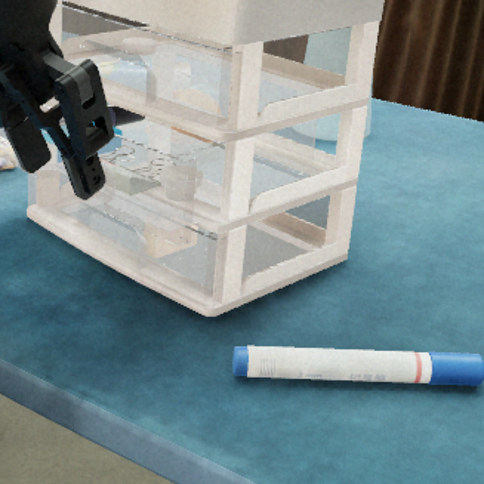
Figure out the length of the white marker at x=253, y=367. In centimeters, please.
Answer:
11.7
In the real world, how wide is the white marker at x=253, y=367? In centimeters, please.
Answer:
1.8
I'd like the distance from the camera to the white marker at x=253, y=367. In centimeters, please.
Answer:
55.0
